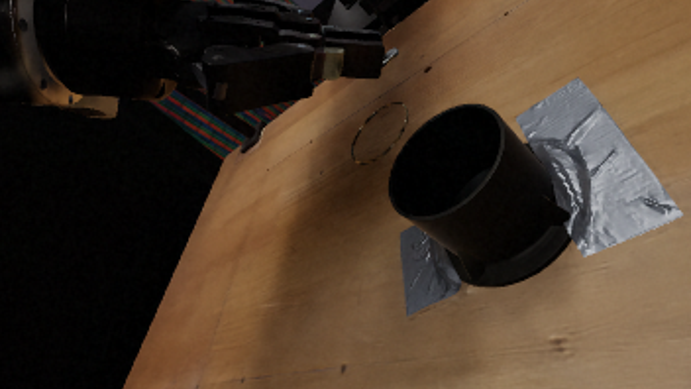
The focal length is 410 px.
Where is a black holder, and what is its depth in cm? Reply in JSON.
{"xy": [491, 193], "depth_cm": 20.5}
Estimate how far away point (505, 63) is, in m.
0.347
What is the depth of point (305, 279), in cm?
39.1
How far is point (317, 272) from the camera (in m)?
0.383
